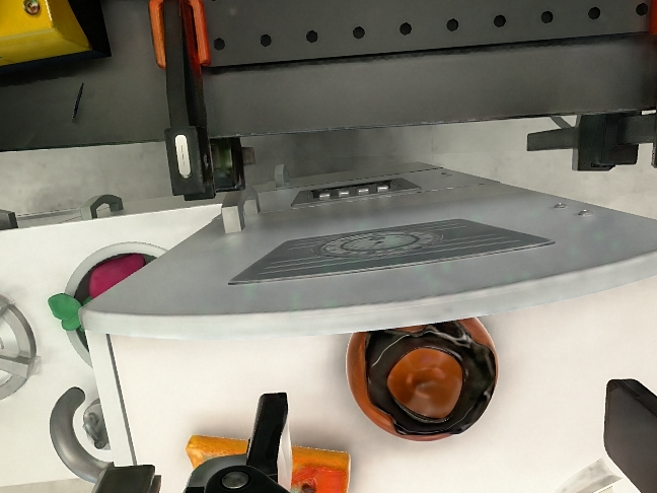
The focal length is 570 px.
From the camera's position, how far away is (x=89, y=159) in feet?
3.403

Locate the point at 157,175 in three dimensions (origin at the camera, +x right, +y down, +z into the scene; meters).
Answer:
(-0.314, -0.129, 1.042)

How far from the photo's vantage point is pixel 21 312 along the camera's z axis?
0.626m

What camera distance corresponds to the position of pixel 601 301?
23.6cm

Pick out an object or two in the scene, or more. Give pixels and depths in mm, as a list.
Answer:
- black orange clamp (189, 169): 288 mm
- grey panel (459, 226): 293 mm

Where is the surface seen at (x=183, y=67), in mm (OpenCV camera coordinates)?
(-73, -90, 285)

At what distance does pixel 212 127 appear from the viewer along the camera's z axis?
0.328 m

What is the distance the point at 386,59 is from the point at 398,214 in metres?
0.102

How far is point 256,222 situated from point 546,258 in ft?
0.871

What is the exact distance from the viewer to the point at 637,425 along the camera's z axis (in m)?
0.136

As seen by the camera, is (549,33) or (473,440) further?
(549,33)

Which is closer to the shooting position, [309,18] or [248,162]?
[309,18]

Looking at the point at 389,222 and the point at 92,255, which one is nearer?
the point at 389,222

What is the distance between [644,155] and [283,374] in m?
1.014

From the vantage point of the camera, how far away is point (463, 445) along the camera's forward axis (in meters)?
0.248

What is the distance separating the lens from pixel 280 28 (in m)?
0.308

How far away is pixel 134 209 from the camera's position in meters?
0.786

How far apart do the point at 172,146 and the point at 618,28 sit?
0.807ft
